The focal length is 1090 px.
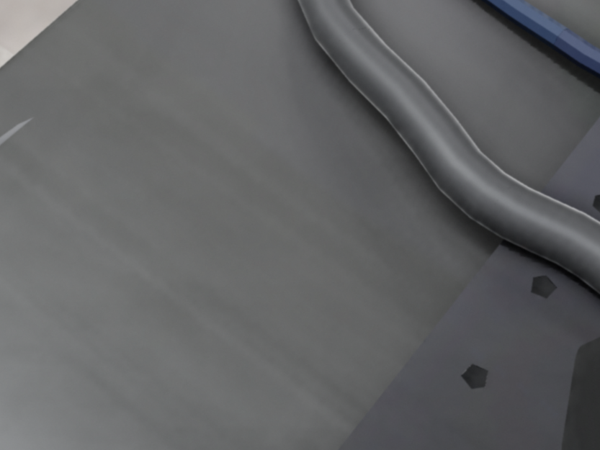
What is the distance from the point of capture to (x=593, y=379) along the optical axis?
8.5 centimetres

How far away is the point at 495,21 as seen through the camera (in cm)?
27.8

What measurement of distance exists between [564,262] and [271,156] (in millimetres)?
74

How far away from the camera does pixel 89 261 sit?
243 mm

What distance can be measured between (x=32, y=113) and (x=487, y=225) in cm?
11.3

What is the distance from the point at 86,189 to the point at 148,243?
0.069 ft

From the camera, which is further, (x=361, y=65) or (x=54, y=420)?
(x=361, y=65)

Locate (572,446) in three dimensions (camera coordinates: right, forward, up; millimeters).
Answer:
(23, 90, -18)

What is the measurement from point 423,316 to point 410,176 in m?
0.036

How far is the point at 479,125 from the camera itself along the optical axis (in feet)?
0.861

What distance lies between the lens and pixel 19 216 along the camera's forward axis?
248 millimetres

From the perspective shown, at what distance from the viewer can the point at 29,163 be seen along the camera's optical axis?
0.255 metres

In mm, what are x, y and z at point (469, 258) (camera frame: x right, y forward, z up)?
(38, 245, -8)

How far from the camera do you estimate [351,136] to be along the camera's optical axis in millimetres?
260

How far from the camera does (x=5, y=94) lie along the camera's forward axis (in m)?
0.265

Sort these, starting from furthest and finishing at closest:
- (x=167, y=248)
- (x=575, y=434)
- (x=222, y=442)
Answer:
(x=167, y=248) → (x=222, y=442) → (x=575, y=434)

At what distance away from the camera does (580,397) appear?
8.8cm

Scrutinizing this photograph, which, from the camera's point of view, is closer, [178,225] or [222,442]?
[222,442]

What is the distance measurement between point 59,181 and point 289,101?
0.192 feet

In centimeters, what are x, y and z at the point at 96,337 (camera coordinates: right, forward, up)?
(-4.4, 23.4, -2.4)

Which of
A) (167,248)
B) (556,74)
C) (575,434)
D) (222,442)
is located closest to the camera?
(575,434)

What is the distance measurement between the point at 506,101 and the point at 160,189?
0.087m

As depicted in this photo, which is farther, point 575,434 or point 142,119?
point 142,119
